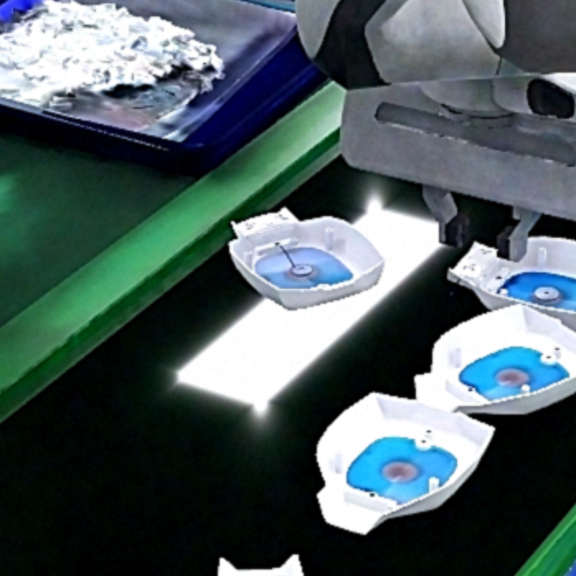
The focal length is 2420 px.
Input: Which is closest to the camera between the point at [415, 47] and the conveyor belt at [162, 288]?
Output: The point at [415, 47].
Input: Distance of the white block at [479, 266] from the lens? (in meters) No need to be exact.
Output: 1.6 m.
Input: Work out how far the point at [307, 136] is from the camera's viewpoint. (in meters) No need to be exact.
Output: 1.8 m.
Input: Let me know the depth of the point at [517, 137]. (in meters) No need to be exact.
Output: 1.5 m.
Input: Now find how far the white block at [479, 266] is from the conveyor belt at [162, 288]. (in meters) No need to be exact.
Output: 0.2 m.
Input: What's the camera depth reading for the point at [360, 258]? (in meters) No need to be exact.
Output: 1.6 m.
